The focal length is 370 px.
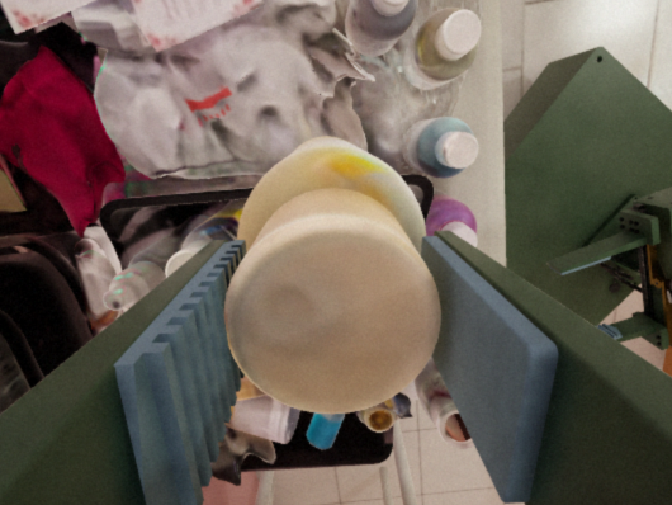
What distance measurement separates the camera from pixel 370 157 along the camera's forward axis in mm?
102

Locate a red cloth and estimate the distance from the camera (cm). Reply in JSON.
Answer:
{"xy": [70, 145], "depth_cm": 36.7}

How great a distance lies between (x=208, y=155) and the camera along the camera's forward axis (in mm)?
343

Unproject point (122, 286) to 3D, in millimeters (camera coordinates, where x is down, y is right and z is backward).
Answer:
(27, -164, -284)

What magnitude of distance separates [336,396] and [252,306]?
2.3 centimetres

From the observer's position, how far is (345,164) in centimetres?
9.3

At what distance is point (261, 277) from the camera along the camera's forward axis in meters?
0.060

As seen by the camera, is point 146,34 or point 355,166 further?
point 146,34

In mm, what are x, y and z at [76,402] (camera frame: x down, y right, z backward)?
(13, -22, -31)

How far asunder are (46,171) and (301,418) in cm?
40.0

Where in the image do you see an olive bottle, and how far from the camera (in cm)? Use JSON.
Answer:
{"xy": [443, 70], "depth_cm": 32.8}

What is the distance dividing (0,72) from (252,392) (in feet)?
1.330

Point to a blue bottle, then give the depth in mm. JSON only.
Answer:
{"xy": [432, 131], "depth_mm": 346}

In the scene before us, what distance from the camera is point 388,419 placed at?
1.354ft

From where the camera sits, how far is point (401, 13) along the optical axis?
31.4cm

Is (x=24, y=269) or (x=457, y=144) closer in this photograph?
(x=457, y=144)

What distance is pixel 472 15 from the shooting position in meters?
0.287

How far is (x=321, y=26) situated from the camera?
0.341 metres

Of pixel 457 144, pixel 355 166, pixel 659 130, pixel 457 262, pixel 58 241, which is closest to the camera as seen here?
pixel 457 262

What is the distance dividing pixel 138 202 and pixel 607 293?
112.6cm
